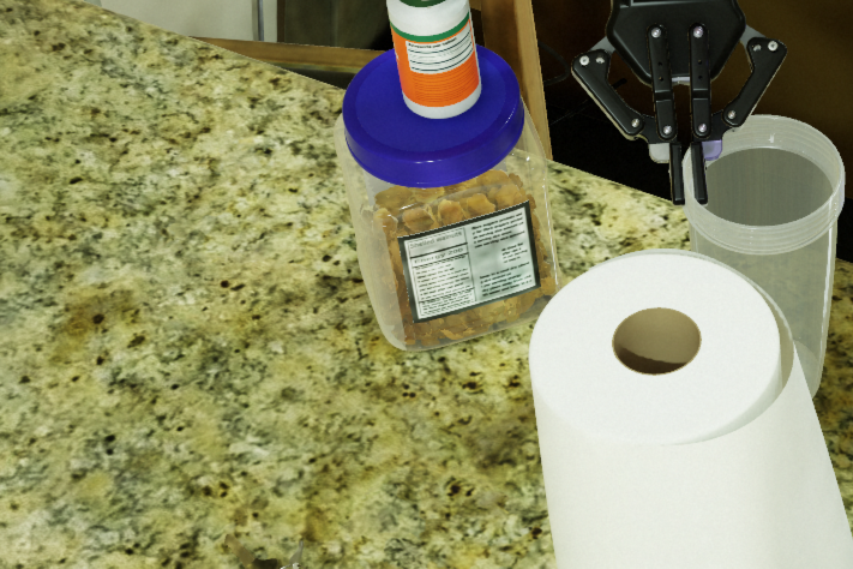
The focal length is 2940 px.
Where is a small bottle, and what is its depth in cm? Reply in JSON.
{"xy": [446, 70], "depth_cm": 182.0}
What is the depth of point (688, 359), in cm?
159.4
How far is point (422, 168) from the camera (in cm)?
182.8
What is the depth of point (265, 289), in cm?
199.4
